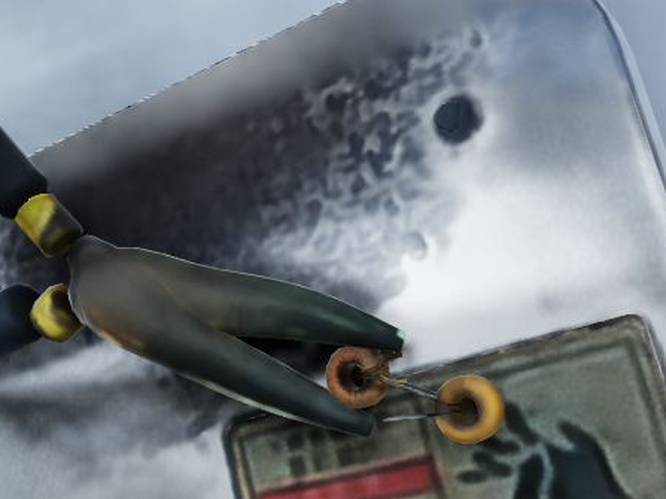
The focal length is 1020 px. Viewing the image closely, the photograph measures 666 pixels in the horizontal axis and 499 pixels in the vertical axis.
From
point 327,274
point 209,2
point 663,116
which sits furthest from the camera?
point 209,2

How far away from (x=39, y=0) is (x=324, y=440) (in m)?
0.153

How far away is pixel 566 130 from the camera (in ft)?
0.487

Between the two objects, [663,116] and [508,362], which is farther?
[663,116]

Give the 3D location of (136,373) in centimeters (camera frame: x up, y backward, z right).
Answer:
(-2.2, -18.1, -3.5)

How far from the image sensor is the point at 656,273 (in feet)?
0.467

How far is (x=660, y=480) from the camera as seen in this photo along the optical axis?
14.0 centimetres

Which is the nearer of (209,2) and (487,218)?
(487,218)

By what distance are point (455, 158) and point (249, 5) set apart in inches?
3.60

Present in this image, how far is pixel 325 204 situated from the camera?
0.165 m

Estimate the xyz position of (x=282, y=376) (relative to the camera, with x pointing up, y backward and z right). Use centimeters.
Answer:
(-2.0, -15.9, -0.8)

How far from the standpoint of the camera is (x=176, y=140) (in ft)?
0.587

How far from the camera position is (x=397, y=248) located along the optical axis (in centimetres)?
15.9

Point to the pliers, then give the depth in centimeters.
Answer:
[181, 318], 15.9 centimeters

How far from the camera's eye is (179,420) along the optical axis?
0.176 metres

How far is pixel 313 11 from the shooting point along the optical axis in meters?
0.221

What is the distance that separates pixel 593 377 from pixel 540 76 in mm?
44

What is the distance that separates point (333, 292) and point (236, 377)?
21 millimetres

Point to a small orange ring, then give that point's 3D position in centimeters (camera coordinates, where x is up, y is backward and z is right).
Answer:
[441,405], at (-2.3, -15.0, 1.6)
